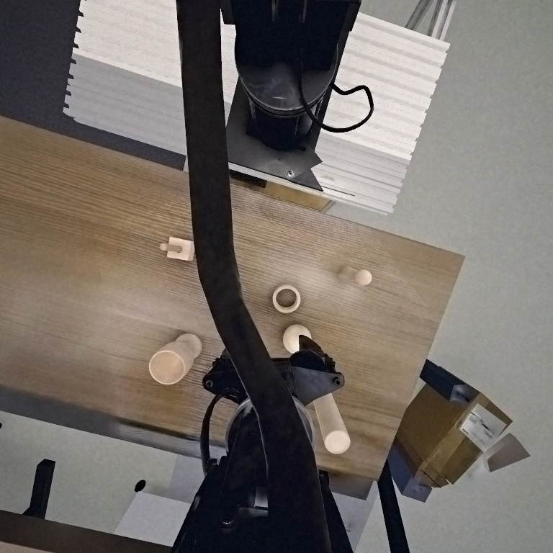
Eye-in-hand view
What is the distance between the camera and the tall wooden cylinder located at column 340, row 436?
19.6 cm
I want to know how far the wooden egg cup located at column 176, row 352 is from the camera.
22.1 cm
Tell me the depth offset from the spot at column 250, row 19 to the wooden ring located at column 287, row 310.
12.2 cm
